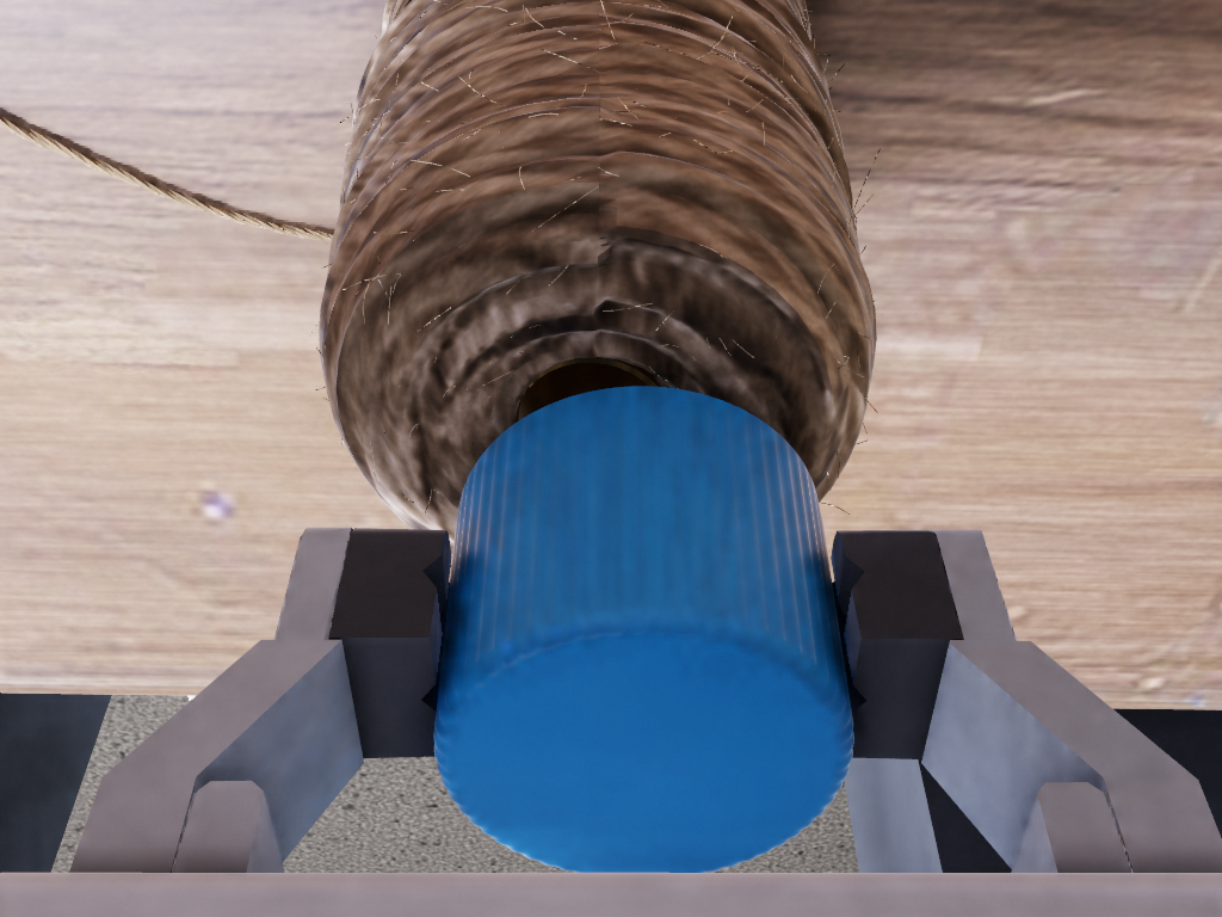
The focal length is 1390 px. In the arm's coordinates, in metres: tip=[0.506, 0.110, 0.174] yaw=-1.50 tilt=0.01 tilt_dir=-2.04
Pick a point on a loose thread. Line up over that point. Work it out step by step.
Loose thread: at (29, 133)
Spot straight below the gripper: (624, 68)
Error right in the picture ≈ -0.106 m
Error up in the picture ≈ -0.012 m
Picture right, in the arm's axes = (cos(yaw), sin(yaw)) = (cos(-1.50), sin(-1.50)) = (0.071, -0.997)
Picture up, in the arm's axes = (-sin(yaw), cos(yaw)) = (0.997, 0.071)
Move = error right × picture right + error up × picture up = -0.106 × (0.071, -0.997) + (-0.012) × (0.997, 0.071) = (-0.019, 0.105) m
Goal = tip + move = (0.506, 0.110) + (-0.019, 0.105) = (0.487, 0.215) m
Distance to move = √((-0.019)² + 0.105²) = 0.107 m
Lined up to begin with (within 0.02 m)? 0.107 ≥ 0.02, so no
